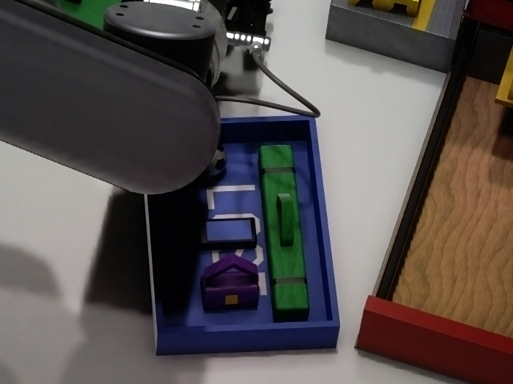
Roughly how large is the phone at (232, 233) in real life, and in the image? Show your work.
Actual span: about 3.4 cm
Endpoints: (197, 235), (256, 232)
Apparent span = sqrt((256 - 197)^2 + (235 - 232)^2) = 59 px
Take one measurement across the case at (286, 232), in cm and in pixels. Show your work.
Actual span: about 2.2 cm
Endpoints: (265, 235), (302, 231)
Apparent span = sqrt((302 - 265)^2 + (235 - 231)^2) = 37 px
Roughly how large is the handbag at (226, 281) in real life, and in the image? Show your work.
Actual span: about 3.5 cm
Endpoints: (199, 283), (258, 279)
Apparent span = sqrt((258 - 199)^2 + (283 - 279)^2) = 59 px
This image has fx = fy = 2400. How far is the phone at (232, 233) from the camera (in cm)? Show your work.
Distance = focal length * actual span / apparent span = 2400 * 3.4 / 59 = 138.3 cm
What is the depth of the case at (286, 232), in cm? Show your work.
Distance = focal length * actual span / apparent span = 2400 * 2.2 / 37 = 142.7 cm
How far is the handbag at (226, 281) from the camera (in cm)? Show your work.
Distance = focal length * actual span / apparent span = 2400 * 3.5 / 59 = 142.4 cm
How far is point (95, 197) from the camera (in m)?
1.431
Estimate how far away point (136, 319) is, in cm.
138.7
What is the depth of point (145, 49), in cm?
118.6
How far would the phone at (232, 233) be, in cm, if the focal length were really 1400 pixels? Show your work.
Distance = focal length * actual span / apparent span = 1400 * 3.4 / 59 = 80.7 cm
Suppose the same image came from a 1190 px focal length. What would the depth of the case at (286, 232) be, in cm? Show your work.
Distance = focal length * actual span / apparent span = 1190 * 2.2 / 37 = 70.8 cm
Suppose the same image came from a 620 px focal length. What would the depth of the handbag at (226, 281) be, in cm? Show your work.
Distance = focal length * actual span / apparent span = 620 * 3.5 / 59 = 36.8 cm
